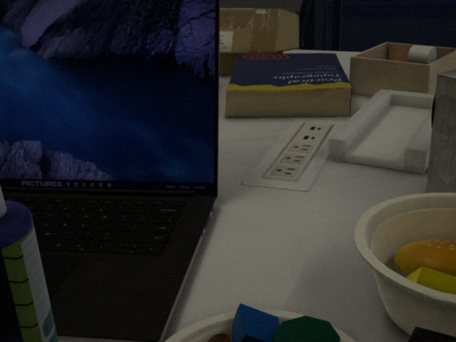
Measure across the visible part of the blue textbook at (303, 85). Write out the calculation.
Real size ~ 18.1 cm
Endpoints: (227, 85), (350, 85)
Size in pixels = 350 - 227 = 123 px
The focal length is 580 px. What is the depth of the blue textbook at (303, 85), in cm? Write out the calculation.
Distance from the camera = focal length * real size / size in pixels = 580 * 18.1 / 123 = 85.3 cm
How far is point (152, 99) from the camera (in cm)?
61.0
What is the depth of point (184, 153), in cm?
60.6
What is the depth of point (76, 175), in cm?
62.7
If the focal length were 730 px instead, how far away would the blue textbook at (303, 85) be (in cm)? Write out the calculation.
Distance from the camera = focal length * real size / size in pixels = 730 * 18.1 / 123 = 107.4 cm
